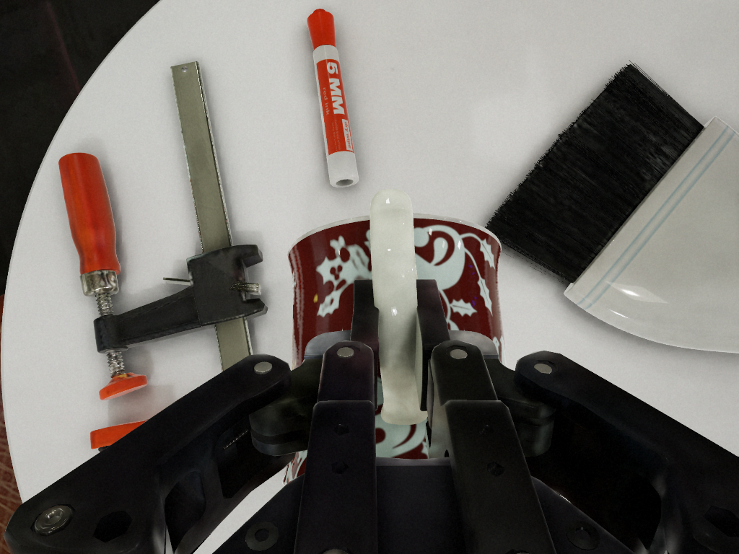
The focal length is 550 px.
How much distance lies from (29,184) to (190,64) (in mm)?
975

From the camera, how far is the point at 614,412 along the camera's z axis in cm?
10.9

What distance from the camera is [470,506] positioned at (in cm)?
8.5

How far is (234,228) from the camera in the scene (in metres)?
0.354

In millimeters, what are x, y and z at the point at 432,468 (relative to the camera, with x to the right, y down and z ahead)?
(11, 34, 99)

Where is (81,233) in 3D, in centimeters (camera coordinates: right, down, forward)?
(-17.2, -2.6, 33.1)

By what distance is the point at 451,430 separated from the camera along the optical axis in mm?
100

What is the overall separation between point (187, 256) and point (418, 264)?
206mm

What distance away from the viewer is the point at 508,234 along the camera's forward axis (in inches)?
13.23

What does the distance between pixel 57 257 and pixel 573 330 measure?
1.070 ft

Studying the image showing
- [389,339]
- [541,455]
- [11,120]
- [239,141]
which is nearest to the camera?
[541,455]

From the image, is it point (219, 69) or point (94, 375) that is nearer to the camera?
point (94, 375)

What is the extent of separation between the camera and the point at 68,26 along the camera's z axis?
3.954 feet

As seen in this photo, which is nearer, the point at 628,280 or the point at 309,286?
the point at 309,286

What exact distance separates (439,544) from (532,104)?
13.23 inches

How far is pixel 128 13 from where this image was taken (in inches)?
47.47

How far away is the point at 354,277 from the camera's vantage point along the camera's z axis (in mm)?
196
